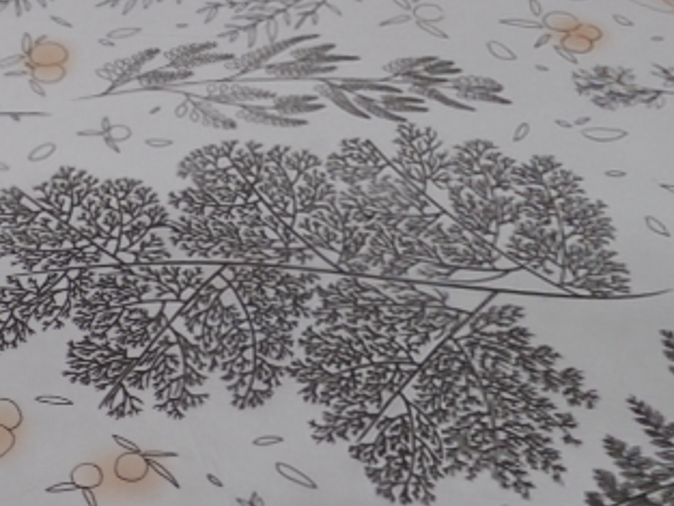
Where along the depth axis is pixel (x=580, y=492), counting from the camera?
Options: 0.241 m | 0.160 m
0.241 m
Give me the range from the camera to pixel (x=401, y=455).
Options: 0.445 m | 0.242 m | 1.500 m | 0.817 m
0.242 m
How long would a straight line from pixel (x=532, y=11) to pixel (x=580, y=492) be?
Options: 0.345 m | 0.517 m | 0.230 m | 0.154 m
0.154 m
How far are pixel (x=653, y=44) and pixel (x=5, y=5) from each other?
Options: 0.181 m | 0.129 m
0.181 m
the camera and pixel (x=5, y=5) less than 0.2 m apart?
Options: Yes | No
No
